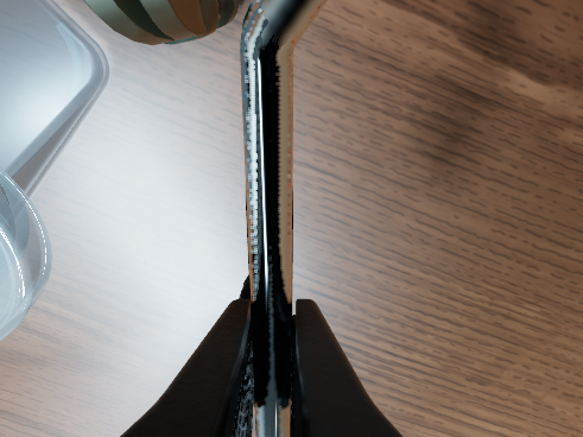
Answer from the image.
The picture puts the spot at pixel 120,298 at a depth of 24.5 centimeters.
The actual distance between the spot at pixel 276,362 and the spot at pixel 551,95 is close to 14.0 centimeters.
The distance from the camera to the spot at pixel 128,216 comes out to 22.1 centimeters.
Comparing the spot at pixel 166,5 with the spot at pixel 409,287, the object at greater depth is the spot at pixel 409,287.
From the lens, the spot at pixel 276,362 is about 9.1 centimeters away.
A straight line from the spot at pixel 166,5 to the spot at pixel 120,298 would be 15.9 centimeters long.
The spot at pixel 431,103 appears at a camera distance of 18.6 centimeters.
